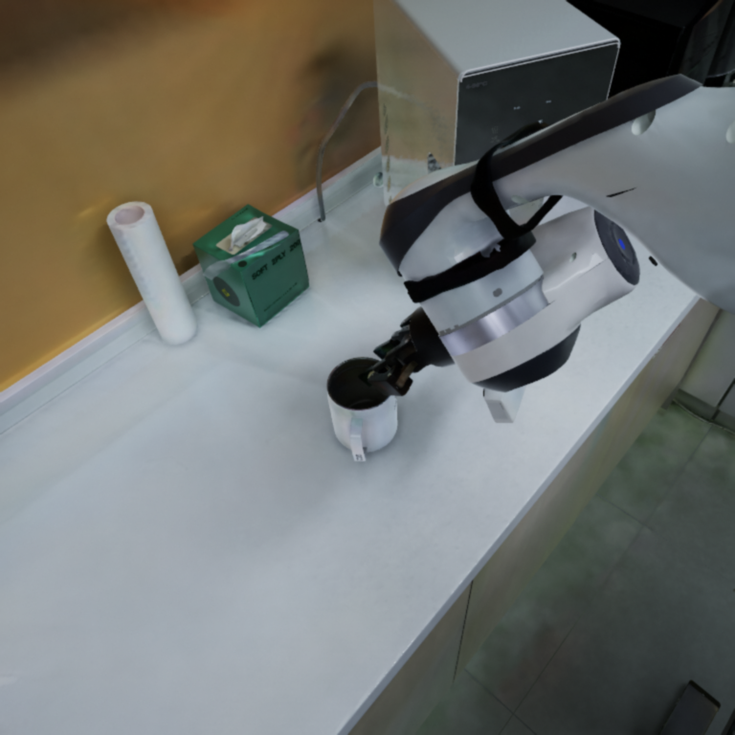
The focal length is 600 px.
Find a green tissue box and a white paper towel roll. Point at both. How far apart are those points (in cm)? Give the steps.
Green tissue box: at (280, 273), depth ≈ 90.7 cm
White paper towel roll: at (167, 289), depth ≈ 84.2 cm
Offset in the image plane ≈ 15.2 cm
Depth offset = 90.7 - 84.2 = 6.5 cm
Total distance = sqrt(offset in the image plane^2 + depth offset^2) = sqrt(15.2^2 + 6.5^2) = 16.5 cm
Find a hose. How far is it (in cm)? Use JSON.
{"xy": [345, 105], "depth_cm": 94.6}
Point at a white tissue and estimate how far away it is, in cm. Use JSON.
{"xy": [238, 236], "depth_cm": 86.2}
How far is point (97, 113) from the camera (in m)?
0.737
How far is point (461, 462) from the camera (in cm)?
75.5
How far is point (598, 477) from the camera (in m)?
1.336
